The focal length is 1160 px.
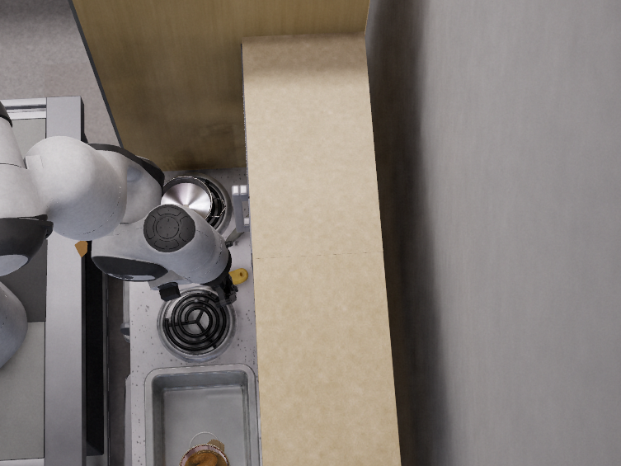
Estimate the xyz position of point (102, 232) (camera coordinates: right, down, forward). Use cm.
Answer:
(-26.1, -0.1, 146.4)

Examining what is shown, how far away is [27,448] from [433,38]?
0.91m

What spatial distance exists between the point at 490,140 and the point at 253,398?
896mm

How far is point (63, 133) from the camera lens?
6.560ft

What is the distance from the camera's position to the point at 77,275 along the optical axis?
1925mm

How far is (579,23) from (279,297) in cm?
72.7

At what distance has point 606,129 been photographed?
77.9 centimetres

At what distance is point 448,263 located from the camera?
1479mm

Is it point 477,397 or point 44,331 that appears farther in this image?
point 44,331

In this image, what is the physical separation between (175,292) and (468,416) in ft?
1.88

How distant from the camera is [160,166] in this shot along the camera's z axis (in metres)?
2.03

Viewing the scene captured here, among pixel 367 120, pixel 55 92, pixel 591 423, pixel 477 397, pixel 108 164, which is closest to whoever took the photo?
pixel 591 423

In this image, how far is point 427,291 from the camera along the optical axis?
1680mm

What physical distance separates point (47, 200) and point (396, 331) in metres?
0.92

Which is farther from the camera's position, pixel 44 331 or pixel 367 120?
pixel 44 331

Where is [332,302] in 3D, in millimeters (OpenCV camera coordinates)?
(28, 88, 1479)

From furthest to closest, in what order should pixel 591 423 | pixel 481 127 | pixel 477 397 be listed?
1. pixel 477 397
2. pixel 481 127
3. pixel 591 423

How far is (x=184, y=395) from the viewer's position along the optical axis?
2.01m

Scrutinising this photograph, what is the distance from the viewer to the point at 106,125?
8.733ft

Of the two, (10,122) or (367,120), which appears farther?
(367,120)

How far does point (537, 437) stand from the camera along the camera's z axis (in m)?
1.03

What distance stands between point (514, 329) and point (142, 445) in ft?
3.19

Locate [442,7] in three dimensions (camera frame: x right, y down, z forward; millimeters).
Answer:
(161, -276, 1418)
